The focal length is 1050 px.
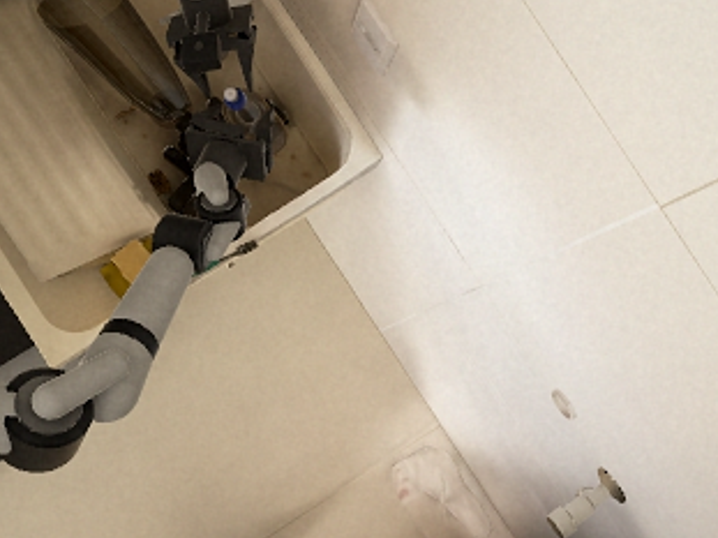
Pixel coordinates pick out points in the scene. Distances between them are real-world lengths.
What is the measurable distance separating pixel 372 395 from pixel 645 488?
43.36 inches

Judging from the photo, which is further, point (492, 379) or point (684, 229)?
point (492, 379)

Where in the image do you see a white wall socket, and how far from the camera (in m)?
(363, 28), 1.239 m

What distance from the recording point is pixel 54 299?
1475mm

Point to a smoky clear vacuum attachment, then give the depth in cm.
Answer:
(153,81), 168.8 cm

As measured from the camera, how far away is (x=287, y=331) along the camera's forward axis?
7.700 ft

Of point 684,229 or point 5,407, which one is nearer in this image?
point 684,229

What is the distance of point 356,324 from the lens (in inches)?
93.23

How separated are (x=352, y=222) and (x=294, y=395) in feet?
1.76

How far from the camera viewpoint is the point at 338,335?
2.36m

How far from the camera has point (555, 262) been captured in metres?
1.13

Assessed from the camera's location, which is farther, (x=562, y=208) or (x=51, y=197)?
(x=51, y=197)

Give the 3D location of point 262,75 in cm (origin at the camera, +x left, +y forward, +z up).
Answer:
(16.4, 178.7, 32.9)

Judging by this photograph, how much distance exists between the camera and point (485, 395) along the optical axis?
5.879 ft

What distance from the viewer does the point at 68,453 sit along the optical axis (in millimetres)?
1062

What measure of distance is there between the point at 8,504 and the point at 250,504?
0.49 metres

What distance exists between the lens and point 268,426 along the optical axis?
2.31 meters

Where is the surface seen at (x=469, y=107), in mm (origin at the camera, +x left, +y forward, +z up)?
(-117, 1095, 171)

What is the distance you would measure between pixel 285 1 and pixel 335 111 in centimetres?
17.2

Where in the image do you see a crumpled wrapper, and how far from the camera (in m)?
(421, 479), 2.323 m
